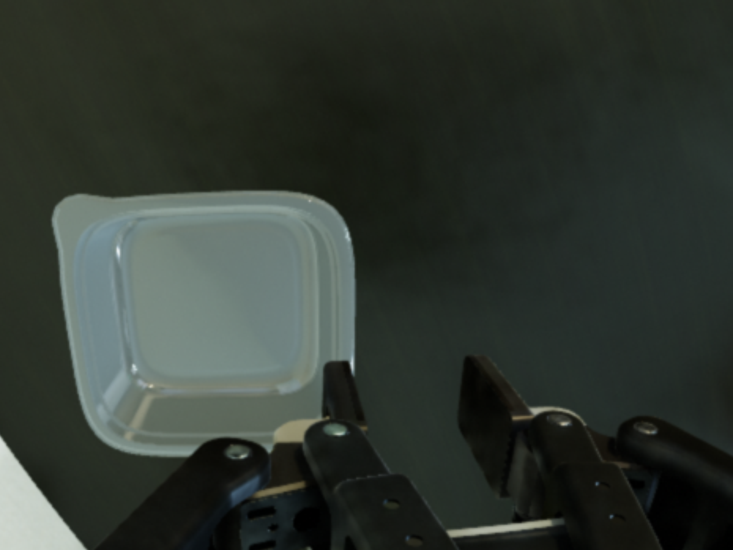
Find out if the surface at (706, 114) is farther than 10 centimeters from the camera Yes.
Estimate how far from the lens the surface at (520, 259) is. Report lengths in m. 0.231
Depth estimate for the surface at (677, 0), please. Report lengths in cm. 21.0
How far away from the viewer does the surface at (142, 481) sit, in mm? 239
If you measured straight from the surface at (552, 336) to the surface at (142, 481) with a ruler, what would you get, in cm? 17.8
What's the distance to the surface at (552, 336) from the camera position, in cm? 24.3
